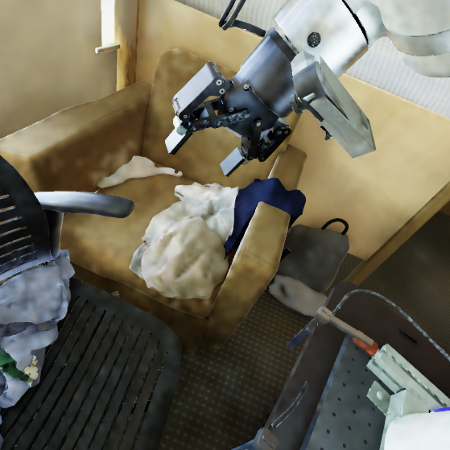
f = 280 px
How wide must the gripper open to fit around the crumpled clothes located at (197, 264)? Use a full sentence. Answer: The crumpled clothes located at (197, 264) measures 0.275 meters across.
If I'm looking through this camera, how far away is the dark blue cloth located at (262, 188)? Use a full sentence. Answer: The camera is separated from the dark blue cloth located at (262, 188) by 0.939 meters.
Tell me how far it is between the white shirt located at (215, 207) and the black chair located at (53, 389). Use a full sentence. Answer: A straight line from the white shirt located at (215, 207) to the black chair located at (53, 389) would be 0.623 meters long.
